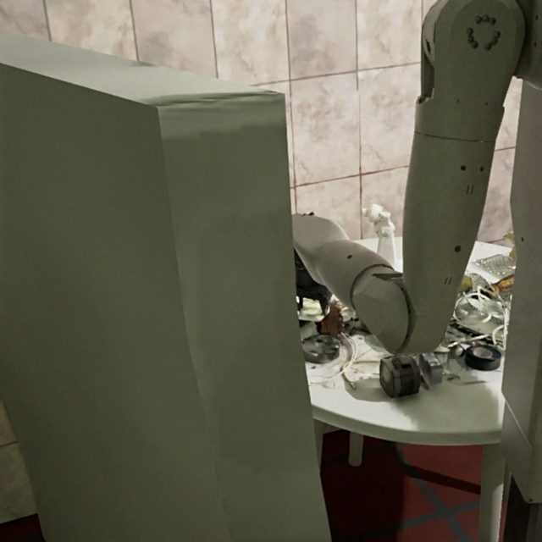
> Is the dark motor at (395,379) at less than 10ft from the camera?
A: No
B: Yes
B
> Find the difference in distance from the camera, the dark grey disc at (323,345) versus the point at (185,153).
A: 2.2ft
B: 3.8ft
A
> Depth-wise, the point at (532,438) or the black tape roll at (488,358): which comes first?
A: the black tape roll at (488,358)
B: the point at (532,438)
B
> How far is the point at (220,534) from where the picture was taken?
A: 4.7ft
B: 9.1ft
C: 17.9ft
A
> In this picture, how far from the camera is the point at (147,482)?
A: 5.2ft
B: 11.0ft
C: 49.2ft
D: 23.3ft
A
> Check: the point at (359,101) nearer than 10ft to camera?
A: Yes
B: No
A
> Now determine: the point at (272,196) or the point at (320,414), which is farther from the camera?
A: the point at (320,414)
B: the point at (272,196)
A
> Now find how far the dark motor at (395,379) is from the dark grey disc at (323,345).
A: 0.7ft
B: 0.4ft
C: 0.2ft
A
